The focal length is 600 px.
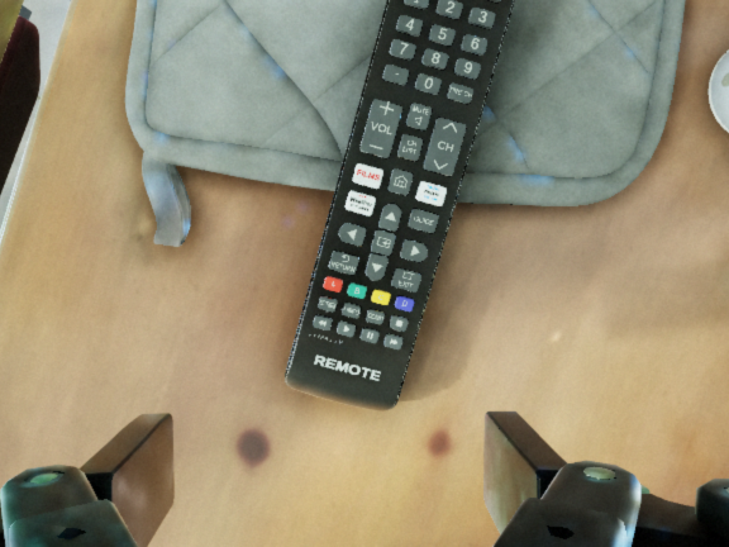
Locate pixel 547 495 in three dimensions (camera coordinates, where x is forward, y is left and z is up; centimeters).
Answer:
(8.6, -2.6, -3.2)

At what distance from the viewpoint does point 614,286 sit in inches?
9.76

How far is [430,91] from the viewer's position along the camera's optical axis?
0.697ft

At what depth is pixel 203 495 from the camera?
0.812ft

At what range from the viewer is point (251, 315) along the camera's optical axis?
24.4 cm

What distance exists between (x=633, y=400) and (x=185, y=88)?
221 mm

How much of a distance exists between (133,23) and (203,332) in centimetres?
12.7

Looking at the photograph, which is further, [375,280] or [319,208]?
[319,208]

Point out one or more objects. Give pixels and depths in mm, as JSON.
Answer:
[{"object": "black remote control", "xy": [405, 141], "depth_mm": 214}]

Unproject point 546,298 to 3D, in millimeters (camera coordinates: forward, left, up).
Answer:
(247, -74, -10)

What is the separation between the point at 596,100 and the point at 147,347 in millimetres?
206

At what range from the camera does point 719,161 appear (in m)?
0.247

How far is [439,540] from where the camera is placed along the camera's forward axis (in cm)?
25.1

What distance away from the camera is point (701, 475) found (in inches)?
9.95

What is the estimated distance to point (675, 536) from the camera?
0.087 meters

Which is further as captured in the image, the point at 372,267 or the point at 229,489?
the point at 229,489

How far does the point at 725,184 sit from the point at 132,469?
24.5 cm

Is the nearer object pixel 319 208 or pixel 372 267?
pixel 372 267
